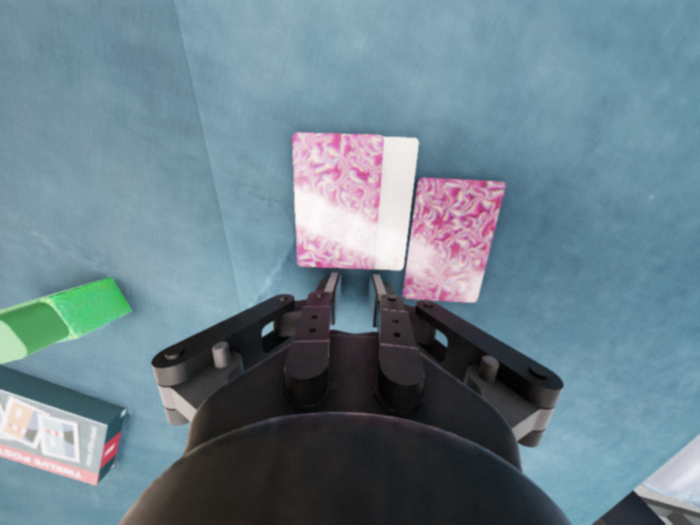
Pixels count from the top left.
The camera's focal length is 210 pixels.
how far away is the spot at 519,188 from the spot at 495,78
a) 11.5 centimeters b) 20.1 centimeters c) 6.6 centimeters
c) 6.6 centimeters
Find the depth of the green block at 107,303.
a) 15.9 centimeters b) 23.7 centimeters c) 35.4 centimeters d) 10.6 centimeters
a) 15.9 centimeters
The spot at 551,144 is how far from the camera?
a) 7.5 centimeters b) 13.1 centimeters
b) 13.1 centimeters
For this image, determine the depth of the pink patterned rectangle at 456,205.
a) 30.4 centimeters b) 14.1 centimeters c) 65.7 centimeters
b) 14.1 centimeters
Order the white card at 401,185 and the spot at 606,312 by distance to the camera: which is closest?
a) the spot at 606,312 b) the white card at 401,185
b) the white card at 401,185
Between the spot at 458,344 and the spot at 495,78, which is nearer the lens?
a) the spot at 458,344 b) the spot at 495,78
a) the spot at 458,344
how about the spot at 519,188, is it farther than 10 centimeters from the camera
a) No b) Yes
b) Yes
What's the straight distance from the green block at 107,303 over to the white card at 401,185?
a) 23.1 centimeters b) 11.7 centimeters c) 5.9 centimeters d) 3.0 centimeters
a) 23.1 centimeters
